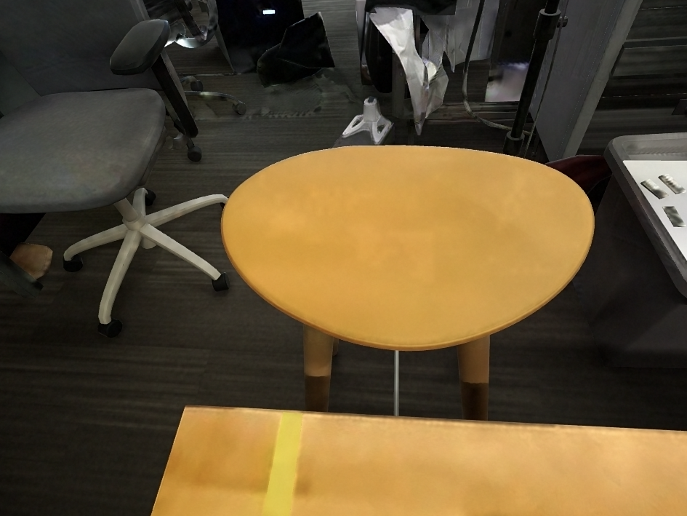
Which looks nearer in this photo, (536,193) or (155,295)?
(536,193)

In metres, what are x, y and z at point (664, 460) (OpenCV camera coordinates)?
(0.275, 0.173, 0.344)

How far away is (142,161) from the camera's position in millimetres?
1048

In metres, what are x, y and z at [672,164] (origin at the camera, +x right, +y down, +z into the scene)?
(0.767, -0.218, 0.928)

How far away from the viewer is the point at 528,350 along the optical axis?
1.21m

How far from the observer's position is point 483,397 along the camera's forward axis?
58.8 cm

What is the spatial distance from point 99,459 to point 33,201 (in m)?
0.72

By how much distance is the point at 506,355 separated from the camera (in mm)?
1210

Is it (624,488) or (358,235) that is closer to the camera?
(624,488)

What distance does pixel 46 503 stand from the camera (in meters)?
1.10

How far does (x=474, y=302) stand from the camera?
413 mm

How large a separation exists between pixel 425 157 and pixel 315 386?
1.224 ft

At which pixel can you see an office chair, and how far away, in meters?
(100, 129), 1.110 meters

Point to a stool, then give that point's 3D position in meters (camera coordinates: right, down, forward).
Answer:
[390,242], at (0.056, -0.018, 0.484)

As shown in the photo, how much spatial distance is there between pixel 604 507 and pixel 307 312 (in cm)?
30.6

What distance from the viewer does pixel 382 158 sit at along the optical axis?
58.9cm

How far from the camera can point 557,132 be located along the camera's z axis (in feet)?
4.33

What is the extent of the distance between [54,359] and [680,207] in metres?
1.80

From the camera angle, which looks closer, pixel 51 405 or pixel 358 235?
pixel 358 235
